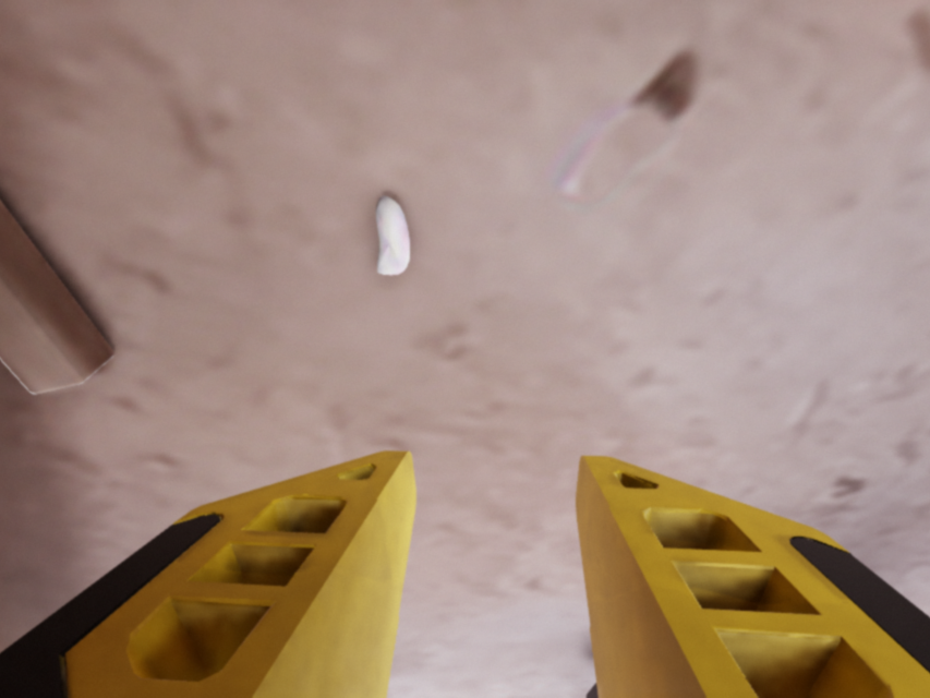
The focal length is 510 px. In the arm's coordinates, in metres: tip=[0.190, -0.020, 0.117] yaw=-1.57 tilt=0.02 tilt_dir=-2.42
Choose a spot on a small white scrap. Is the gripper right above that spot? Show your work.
Small white scrap: at (394, 256)
Spot straight below the gripper: (496, 279)
Error right in the picture: about -0.033 m
Error up in the picture: about 0.011 m
Picture right, in the arm's axes = (cos(yaw), sin(yaw)) = (cos(-1.57), sin(-1.57)) = (0.001, -1.000)
Picture up, in the arm's axes = (-sin(yaw), cos(yaw)) = (1.000, 0.001)
Move = error right * picture right + error up * picture up = -0.033 * (0.001, -1.000) + 0.011 * (1.000, 0.001) = (0.011, 0.033) m
New position = tip + move = (0.190, -0.020) + (0.011, 0.033) = (0.201, 0.013) m
Distance to move = sqrt(0.011^2 + 0.033^2) = 0.035 m
Lined up (within 0.02 m)? 0.035 >= 0.02, so no
